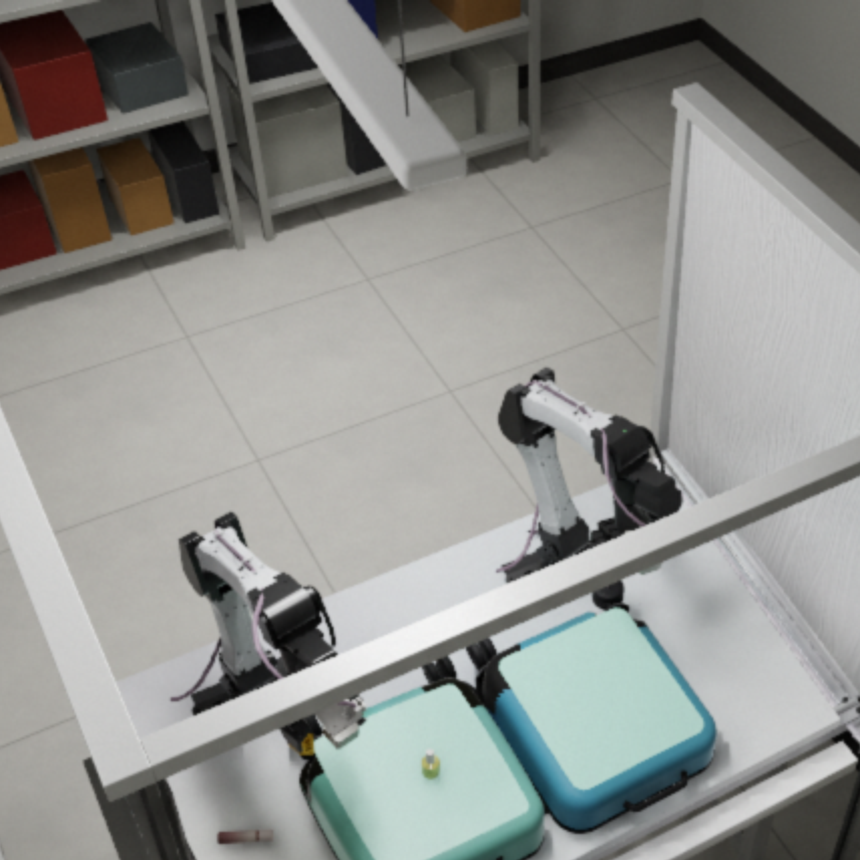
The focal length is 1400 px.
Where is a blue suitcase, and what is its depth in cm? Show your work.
Position in the image: (579, 752)
Edges: (323, 833), (678, 669)
Size in pixels = √((678 − 323)² + (833 − 669)²) = 391 px
Actual size ≈ 66.0 cm
Depth = focal length × actual size ÷ size in pixels = 1400 × 66.0 ÷ 391 = 236.3 cm
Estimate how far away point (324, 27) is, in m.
1.467
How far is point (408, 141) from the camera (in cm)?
132.6
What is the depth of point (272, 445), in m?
3.978
